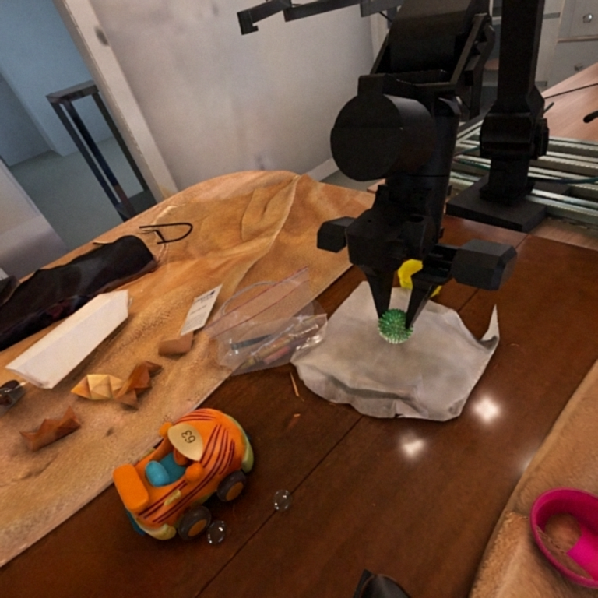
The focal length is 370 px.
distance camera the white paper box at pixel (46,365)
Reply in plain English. Estimated at 458 mm.
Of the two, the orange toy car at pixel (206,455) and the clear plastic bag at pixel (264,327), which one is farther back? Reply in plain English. The clear plastic bag is deeper.
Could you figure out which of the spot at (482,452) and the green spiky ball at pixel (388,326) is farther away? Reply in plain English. The farther one is the green spiky ball at pixel (388,326).
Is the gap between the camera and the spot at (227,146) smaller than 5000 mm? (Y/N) Y
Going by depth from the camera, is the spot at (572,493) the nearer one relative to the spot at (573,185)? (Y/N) Y
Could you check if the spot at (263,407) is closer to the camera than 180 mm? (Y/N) N
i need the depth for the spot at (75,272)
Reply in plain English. Depth: 650 mm.
